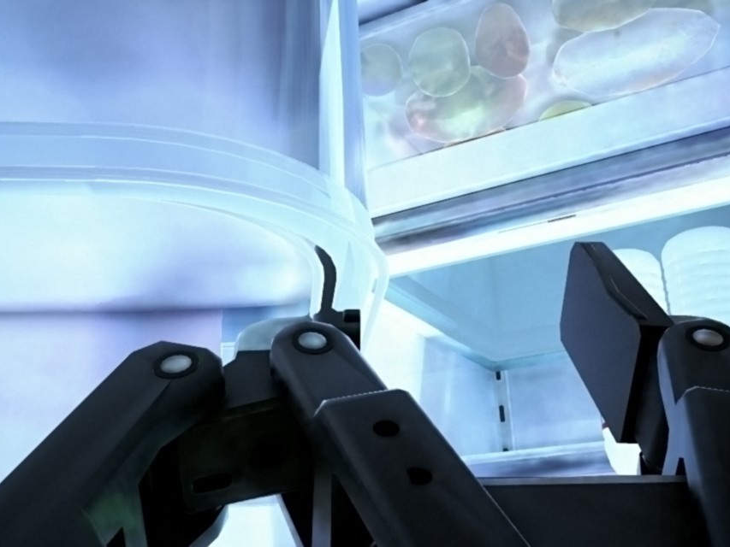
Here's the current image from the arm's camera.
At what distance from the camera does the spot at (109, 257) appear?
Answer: I'd say 369mm.
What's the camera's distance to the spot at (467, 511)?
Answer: That's 85mm.
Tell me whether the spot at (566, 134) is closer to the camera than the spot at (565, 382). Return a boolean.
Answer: true
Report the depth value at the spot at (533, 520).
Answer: The camera is 95mm from the spot at (533, 520).
